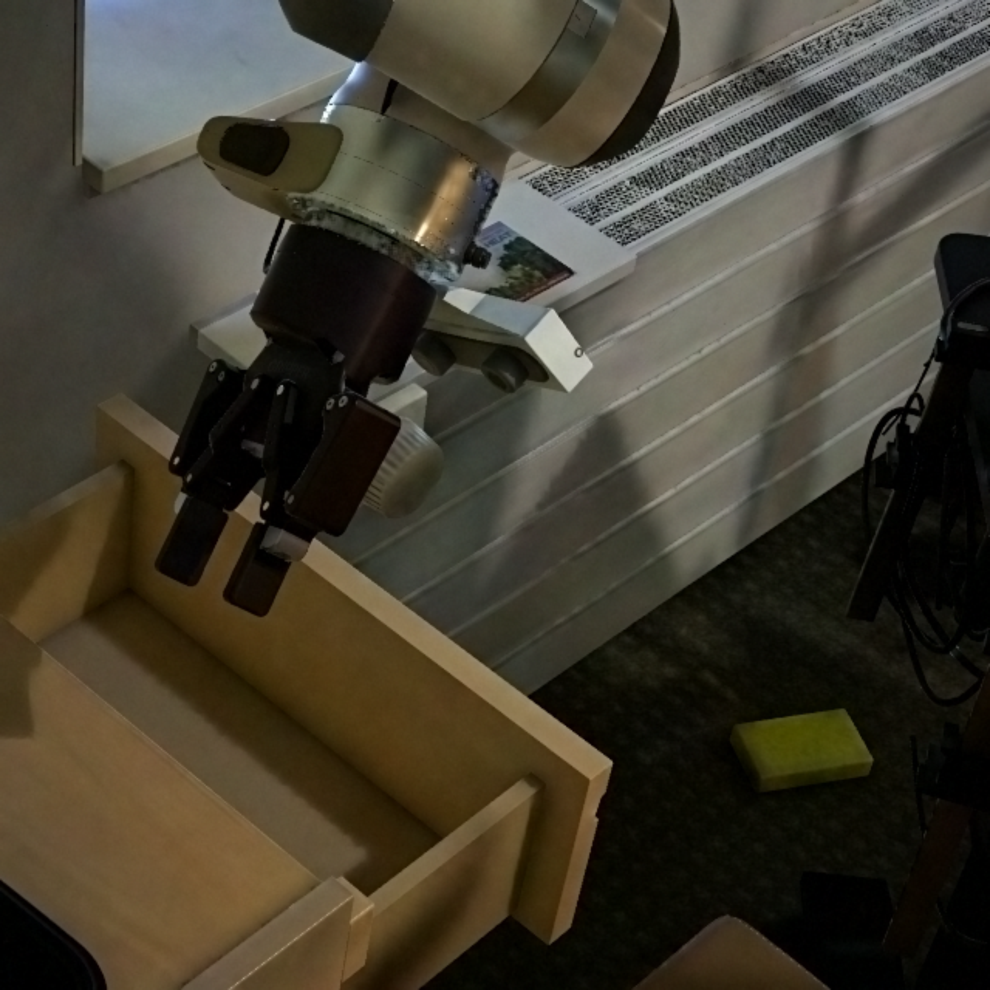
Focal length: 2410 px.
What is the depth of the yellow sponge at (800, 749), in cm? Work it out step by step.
Actual span ≈ 11.7 cm
Edges: (739, 759), (862, 740)
Span in the image = √((862 − 739)² + (759 − 740)²) = 124 px
Distance = focal length × actual span / span in the image = 2410 × 11.7 / 124 = 227.4 cm
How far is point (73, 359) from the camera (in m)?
1.520
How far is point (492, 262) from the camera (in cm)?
168.0
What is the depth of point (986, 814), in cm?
152.6
